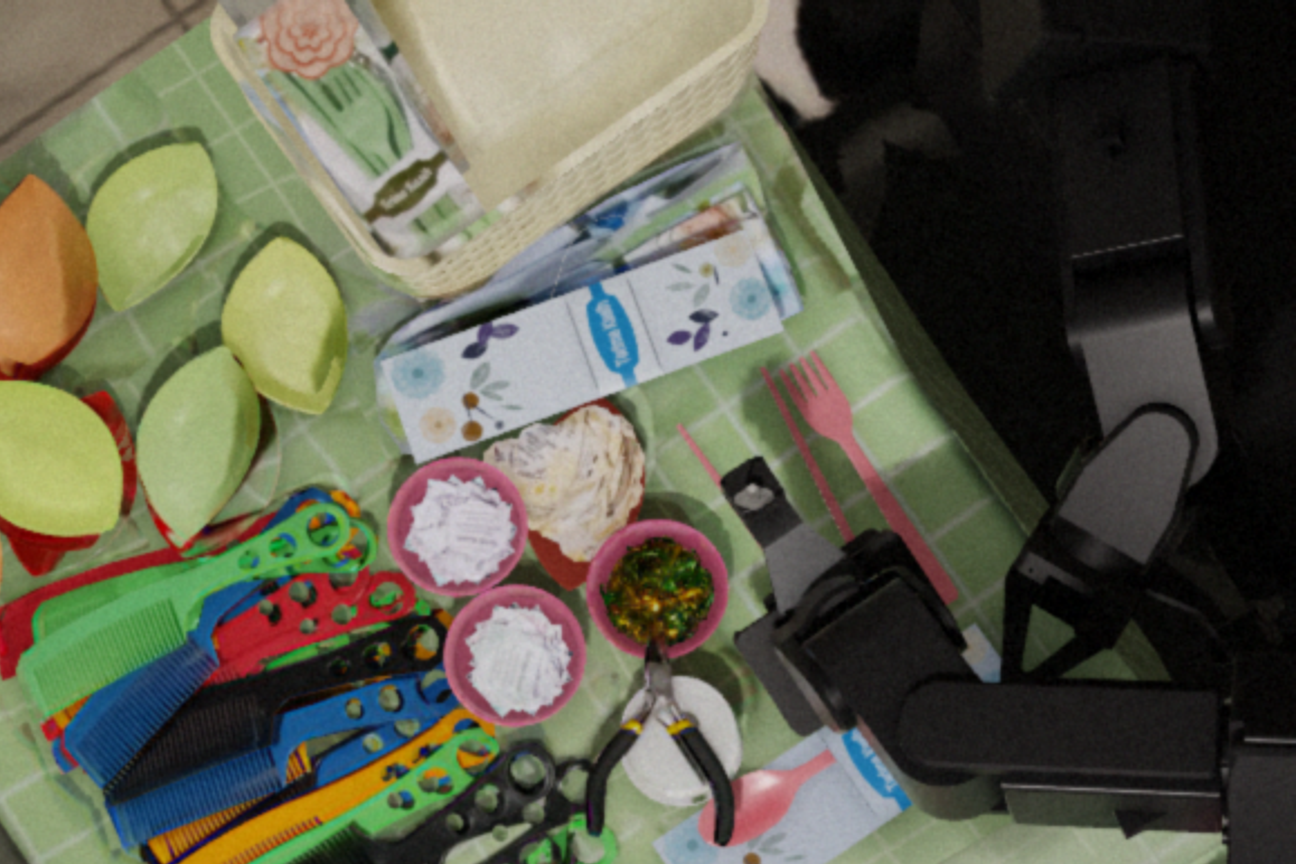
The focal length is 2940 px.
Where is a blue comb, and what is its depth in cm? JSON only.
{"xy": [142, 701], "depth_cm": 162.5}
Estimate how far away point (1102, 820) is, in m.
1.41
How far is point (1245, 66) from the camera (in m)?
1.80
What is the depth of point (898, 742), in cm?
139.8
